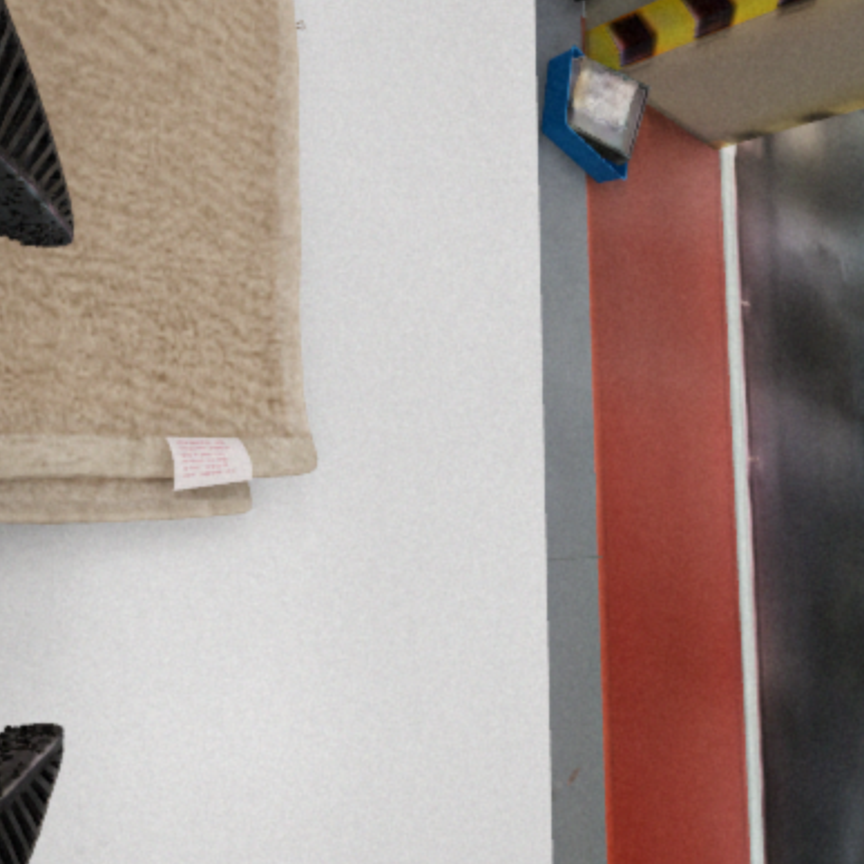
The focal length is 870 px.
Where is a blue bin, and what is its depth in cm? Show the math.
Position in the image: (565, 119)
Endpoints: (575, 162), (602, 64)
Size in the image = √((602 − 575)² + (162 − 64)²) = 102 px
Real size ≈ 23.0 cm
Distance from the camera = focal length × real size ÷ size in the image = 870 × 23.0 ÷ 102 = 196.2 cm
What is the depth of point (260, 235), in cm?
32.4
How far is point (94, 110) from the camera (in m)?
0.286
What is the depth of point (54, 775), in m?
0.159
